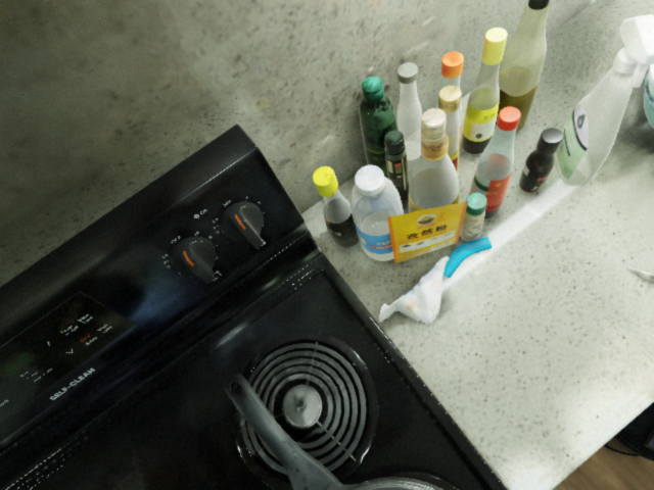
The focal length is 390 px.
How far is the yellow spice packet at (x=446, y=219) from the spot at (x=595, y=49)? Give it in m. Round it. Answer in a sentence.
The estimated distance from the spot at (x=595, y=49) to the yellow spice packet at (x=446, y=219) is 0.57 meters.
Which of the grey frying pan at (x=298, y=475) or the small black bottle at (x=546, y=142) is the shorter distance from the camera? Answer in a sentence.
Of the grey frying pan at (x=298, y=475) and the small black bottle at (x=546, y=142), the lower depth value goes to the grey frying pan.
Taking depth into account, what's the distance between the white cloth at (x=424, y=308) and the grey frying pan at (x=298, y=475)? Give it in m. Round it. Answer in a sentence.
Between the white cloth at (x=424, y=308) and the grey frying pan at (x=298, y=475), the distance is 0.31 meters.
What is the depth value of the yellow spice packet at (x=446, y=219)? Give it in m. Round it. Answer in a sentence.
Looking through the camera, the yellow spice packet at (x=446, y=219) is about 0.59 meters away.
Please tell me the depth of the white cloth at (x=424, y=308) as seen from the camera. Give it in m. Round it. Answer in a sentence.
The z-distance from the camera to the white cloth at (x=424, y=308) is 0.65 meters.
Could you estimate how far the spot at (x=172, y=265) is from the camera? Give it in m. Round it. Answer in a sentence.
Looking through the camera, the spot at (x=172, y=265) is about 0.48 meters away.
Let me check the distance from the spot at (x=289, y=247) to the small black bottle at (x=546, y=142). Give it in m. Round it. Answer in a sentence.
The vector from the spot at (x=289, y=247) to the small black bottle at (x=546, y=142) has a length of 0.42 meters.
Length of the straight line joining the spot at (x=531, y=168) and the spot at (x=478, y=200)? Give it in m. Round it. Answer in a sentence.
Measured point to point, the spot at (x=531, y=168) and the spot at (x=478, y=200) are 0.13 meters apart.
